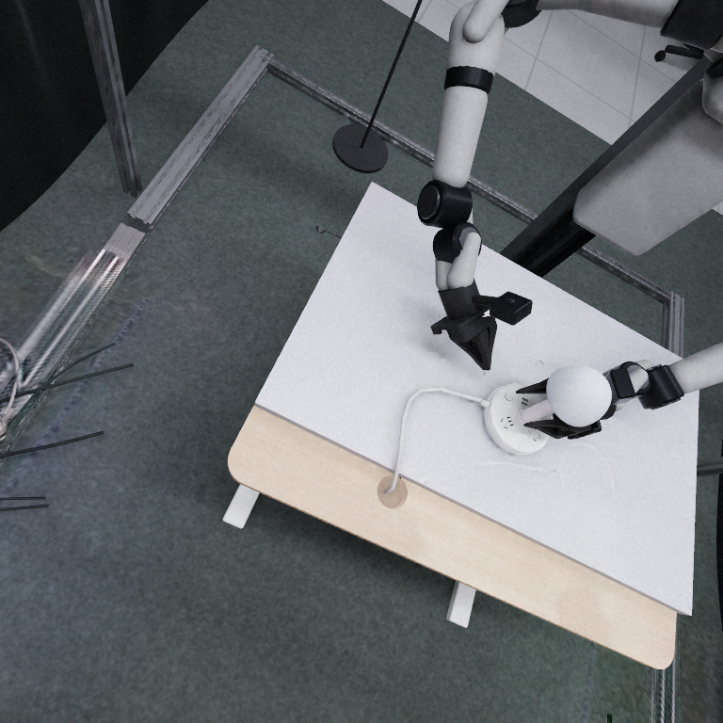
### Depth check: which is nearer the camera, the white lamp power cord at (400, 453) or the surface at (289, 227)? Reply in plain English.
The white lamp power cord at (400, 453).

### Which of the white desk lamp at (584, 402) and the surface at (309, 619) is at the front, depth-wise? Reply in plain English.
The white desk lamp at (584, 402), I think.

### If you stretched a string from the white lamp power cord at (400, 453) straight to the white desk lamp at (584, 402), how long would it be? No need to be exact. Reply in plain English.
26 cm or so.

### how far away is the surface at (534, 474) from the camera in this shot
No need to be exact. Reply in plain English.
The surface at (534, 474) sits about 78 cm away.

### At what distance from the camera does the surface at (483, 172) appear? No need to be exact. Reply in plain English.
The camera is 195 cm from the surface at (483, 172).

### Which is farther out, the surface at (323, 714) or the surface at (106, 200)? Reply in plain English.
Looks like the surface at (106, 200).

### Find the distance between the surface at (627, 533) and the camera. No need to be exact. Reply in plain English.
The depth is 79 cm.

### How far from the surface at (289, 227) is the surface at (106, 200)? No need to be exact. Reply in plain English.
That's roughly 55 cm.

